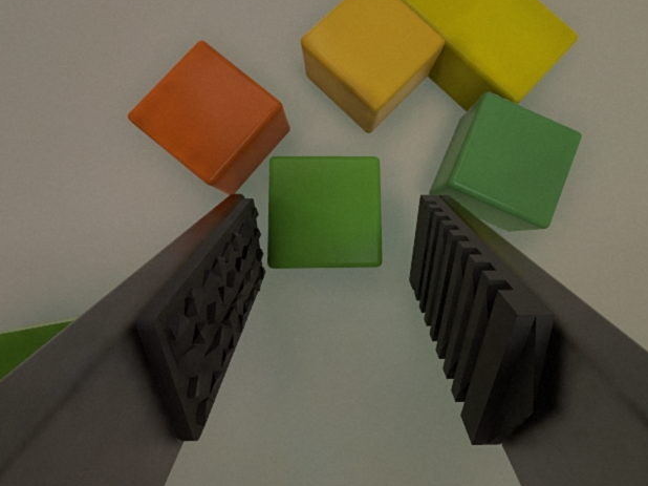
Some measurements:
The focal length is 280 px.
Q: What's the range from the camera to pixel column 544, row 156?
A) 67 millimeters
B) 130 millimeters
C) 254 millimeters
A: A
Q: Camera distance of the small yellow-orange block at column 383, row 33?
A) 131 millimeters
B) 36 millimeters
C) 252 millimeters
D) 69 millimeters
A: D
Q: Estimate how far from the lens the small green block at column 346, row 208 is.
A) 11 millimeters
B) 69 millimeters
C) 20 millimeters
D) 38 millimeters
A: B
Q: The small orange block at column 180, row 113 — depth?
A) 146 millimeters
B) 71 millimeters
C) 34 millimeters
A: B
Q: From the camera, how far is pixel column 508, row 126?
A) 67 millimeters
B) 14 millimeters
C) 23 millimeters
D) 40 millimeters
A: A
Q: How distant is the small orange block at column 180, row 113 from the small yellow-orange block at column 383, row 33?
A) 28 millimeters
B) 118 millimeters
C) 243 millimeters
D) 57 millimeters
A: D
Q: Pixel column 220, row 139: less than 100 millimeters from camera?
A) Yes
B) No
A: A
